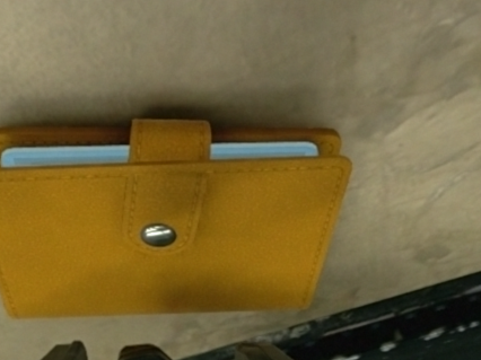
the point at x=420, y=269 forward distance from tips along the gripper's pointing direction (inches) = 2.9
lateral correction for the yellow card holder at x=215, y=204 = right
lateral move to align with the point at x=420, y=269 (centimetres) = right: 10.3
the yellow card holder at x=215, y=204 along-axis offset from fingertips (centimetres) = 4.0
